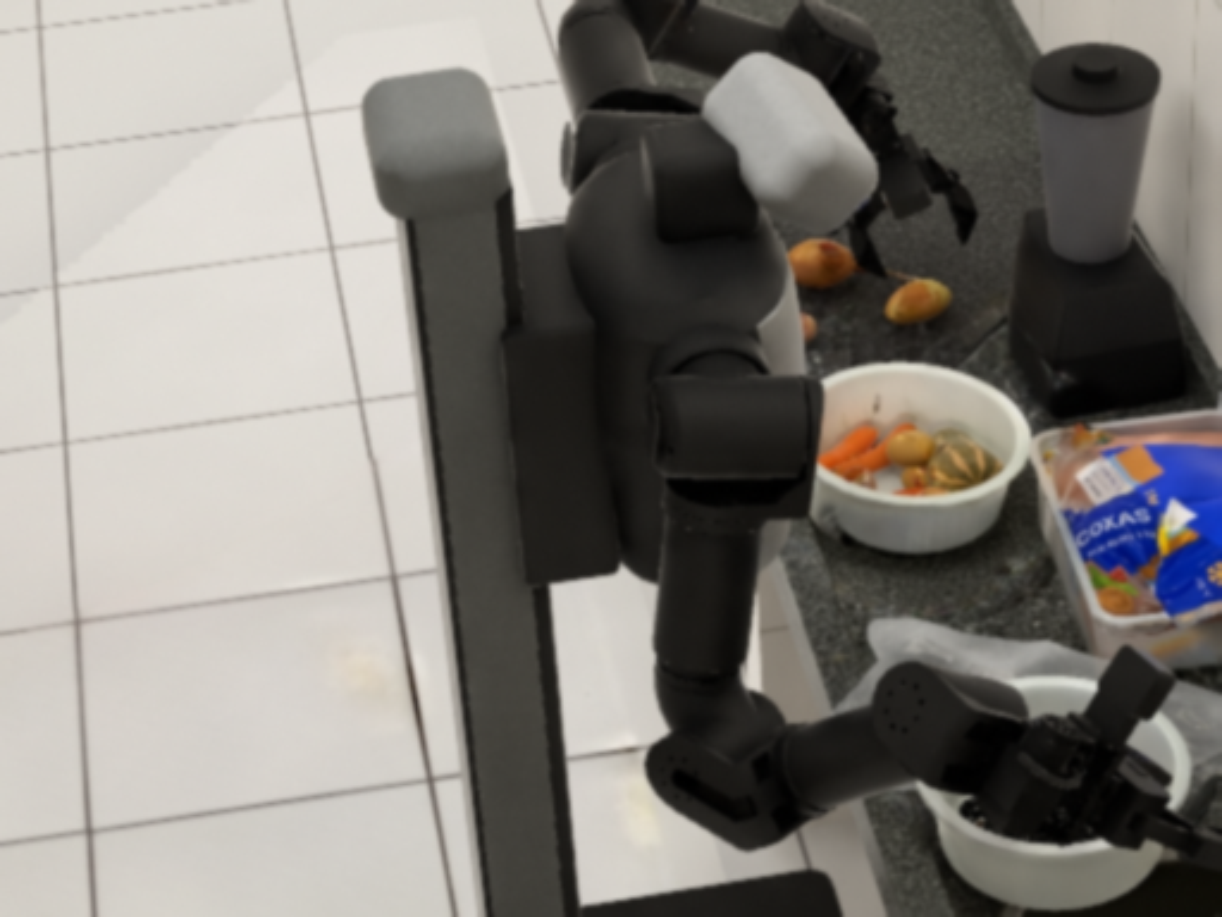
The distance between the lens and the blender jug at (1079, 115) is 3.64 metres.
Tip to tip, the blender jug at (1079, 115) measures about 0.24 metres.
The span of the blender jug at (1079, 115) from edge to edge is 0.11 metres.
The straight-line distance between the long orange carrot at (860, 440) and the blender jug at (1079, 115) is 0.42 metres.
